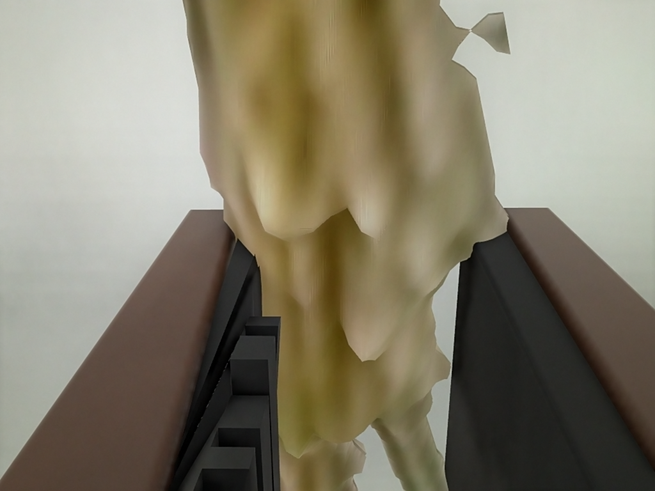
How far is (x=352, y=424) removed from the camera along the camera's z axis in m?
0.06

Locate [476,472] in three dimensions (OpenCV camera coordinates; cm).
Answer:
(1.1, 1.7, 5.4)

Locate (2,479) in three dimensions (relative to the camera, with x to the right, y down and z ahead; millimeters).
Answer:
(-13, 10, 30)

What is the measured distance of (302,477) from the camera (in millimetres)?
65

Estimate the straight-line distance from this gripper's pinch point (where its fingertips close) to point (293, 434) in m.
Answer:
0.01

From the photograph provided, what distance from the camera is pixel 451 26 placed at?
0.166 ft

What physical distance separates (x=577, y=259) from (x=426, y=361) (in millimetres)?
16

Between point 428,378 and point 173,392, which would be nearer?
point 173,392

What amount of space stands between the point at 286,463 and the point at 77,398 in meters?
0.03

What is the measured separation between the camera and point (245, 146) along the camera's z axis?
4.6 cm

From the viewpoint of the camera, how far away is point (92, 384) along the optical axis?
0.04 metres

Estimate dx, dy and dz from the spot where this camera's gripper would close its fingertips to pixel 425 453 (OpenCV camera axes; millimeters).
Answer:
(6, 9, 3)

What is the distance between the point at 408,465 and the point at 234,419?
3.5 cm

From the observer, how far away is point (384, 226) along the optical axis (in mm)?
46

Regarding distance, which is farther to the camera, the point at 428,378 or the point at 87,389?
the point at 428,378

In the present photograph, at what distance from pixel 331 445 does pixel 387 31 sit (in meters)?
0.04

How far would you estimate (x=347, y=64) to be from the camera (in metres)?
0.04

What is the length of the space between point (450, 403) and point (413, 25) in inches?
1.34

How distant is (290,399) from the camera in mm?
54

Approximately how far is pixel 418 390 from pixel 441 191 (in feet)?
0.06

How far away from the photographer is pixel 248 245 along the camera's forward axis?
0.173 feet

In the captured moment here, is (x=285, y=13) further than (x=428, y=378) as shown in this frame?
No

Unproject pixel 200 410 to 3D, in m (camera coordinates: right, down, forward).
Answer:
(-0.006, 0.008, 0.037)
